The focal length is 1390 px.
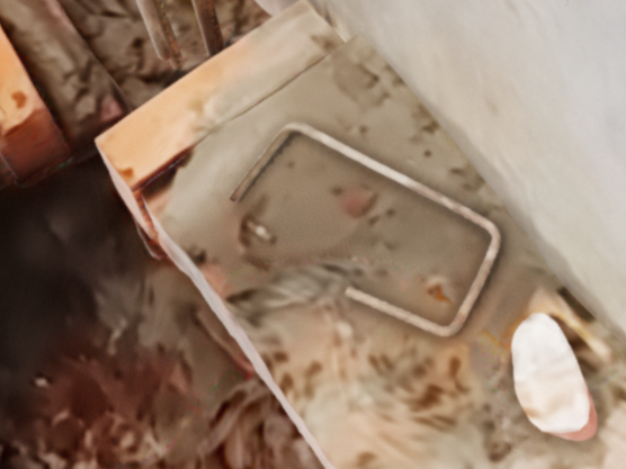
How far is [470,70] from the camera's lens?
27.77 inches

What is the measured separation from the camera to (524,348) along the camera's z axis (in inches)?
29.63

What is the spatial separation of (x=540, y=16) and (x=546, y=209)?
6.81 inches

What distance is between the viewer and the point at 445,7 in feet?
2.22

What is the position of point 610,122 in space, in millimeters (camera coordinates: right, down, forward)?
(125, -47, 586)

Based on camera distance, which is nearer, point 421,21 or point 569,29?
point 569,29

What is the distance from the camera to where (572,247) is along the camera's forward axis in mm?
732

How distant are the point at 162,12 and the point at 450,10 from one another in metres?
0.29

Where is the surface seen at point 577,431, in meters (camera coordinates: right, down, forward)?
(0.136, 0.101, 0.718)

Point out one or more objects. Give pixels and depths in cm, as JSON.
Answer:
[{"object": "loose steel stirrup", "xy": [348, 152], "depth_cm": 80.7}]

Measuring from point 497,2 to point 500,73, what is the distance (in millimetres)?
61

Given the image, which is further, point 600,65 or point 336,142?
point 336,142

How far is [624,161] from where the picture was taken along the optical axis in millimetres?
601

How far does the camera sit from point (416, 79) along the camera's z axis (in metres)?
0.80

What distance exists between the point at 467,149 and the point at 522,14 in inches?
8.03

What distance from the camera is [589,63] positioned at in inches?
22.32

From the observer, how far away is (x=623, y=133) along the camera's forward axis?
0.58 meters

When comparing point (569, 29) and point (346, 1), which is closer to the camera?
point (569, 29)
